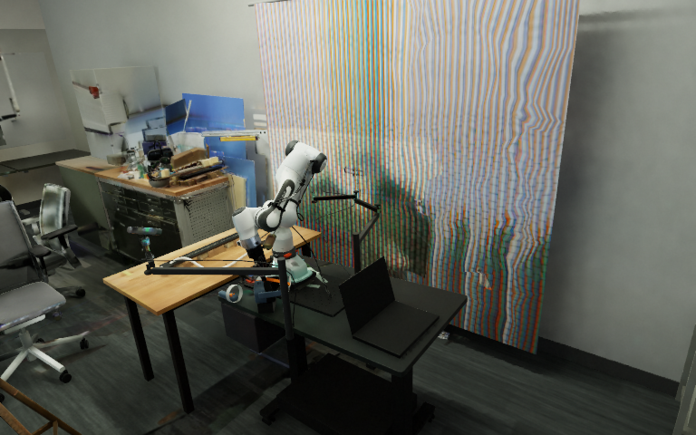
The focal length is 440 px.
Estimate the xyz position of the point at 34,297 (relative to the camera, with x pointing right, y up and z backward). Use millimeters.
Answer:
(-1982, -508, -2790)

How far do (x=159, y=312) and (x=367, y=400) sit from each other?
1.15 m

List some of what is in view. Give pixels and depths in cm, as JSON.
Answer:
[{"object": "long black rail", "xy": [198, 254], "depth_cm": 265.2}, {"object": "laptop", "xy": [398, 335], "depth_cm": 186.3}, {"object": "chair", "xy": [42, 303], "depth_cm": 272.1}, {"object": "stool", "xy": [54, 419], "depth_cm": 217.3}]

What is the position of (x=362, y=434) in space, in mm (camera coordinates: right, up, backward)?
(71, -1038, -2107)

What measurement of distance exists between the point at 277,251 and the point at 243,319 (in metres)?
0.38

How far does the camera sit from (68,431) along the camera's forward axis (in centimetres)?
225.7

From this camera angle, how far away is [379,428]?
2138 millimetres

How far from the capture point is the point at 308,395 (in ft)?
7.76

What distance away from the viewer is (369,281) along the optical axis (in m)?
1.99

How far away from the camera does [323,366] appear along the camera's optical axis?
101.51 inches

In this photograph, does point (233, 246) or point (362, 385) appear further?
point (233, 246)

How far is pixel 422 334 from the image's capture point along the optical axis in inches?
74.05

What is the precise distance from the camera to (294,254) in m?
2.31

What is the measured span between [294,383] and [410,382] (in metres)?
0.73

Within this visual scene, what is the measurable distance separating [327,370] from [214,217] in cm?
174.3

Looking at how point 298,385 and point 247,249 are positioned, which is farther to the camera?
point 298,385

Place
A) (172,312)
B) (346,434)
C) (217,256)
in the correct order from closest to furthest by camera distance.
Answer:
1. (346,434)
2. (172,312)
3. (217,256)

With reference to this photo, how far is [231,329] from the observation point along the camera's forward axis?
2.29m
